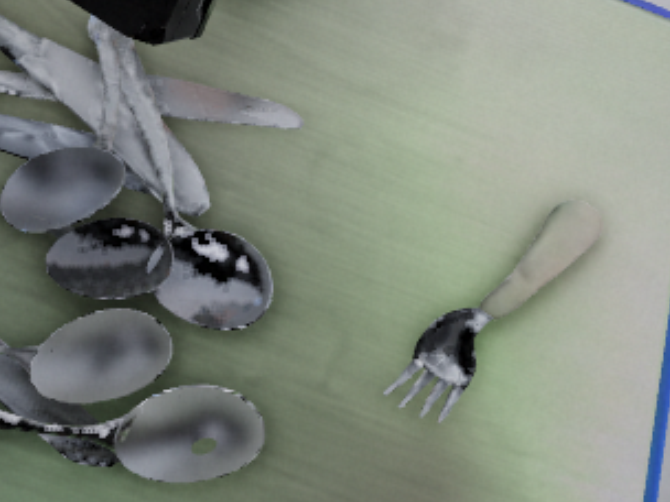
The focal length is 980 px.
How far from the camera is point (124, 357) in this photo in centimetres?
38.3

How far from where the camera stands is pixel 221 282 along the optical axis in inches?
15.99

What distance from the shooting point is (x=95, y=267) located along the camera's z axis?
0.396m

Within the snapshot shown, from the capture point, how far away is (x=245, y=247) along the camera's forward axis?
1.338 feet

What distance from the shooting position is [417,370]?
1.323 feet

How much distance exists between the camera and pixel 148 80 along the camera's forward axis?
0.441m

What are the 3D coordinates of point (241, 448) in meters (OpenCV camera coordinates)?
(-0.035, 0.075, 0.372)

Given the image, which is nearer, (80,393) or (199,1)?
(199,1)

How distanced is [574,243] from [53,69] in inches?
9.47

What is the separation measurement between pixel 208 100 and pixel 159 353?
124mm

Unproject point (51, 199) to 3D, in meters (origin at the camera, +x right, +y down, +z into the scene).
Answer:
(-0.115, -0.021, 0.410)

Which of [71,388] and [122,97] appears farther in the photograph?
[122,97]

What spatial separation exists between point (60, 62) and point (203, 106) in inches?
2.47

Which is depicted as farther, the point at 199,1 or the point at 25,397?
the point at 25,397

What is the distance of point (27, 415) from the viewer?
365mm

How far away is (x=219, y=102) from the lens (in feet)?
1.461

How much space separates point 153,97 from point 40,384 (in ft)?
0.447
